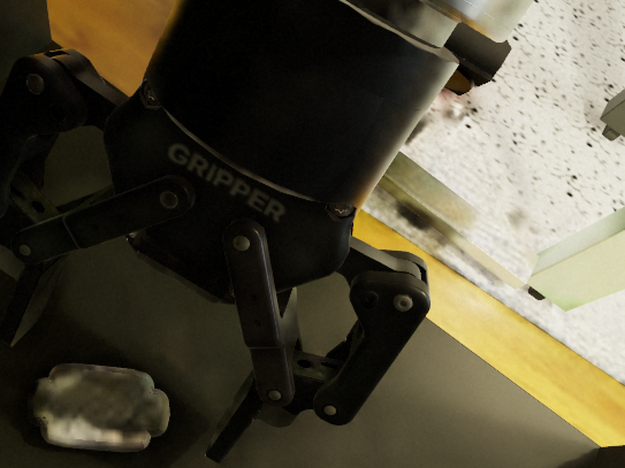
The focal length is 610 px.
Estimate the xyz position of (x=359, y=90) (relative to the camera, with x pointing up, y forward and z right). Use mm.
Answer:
(33, 142, 11)

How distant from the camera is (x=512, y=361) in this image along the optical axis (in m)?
1.17

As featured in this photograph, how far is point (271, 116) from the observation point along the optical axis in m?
0.14

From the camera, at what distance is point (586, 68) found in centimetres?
153.7

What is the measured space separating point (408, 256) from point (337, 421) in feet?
0.20

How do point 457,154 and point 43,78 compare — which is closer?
point 43,78

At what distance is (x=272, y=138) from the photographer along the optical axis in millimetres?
145

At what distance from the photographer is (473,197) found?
4.200 feet

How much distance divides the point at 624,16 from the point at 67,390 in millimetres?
1814

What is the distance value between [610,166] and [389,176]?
0.61 metres

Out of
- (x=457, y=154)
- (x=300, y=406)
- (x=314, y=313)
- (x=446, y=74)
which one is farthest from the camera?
(x=457, y=154)

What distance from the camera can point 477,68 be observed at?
224mm

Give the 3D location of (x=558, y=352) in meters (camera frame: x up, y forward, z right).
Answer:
(-0.230, 1.212, 0.477)

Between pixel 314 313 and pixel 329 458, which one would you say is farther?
pixel 314 313

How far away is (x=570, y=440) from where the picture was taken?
302 millimetres

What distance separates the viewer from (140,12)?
122.0 centimetres

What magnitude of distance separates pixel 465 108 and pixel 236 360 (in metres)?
1.21

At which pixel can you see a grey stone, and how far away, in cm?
(97, 420), 22.9 cm
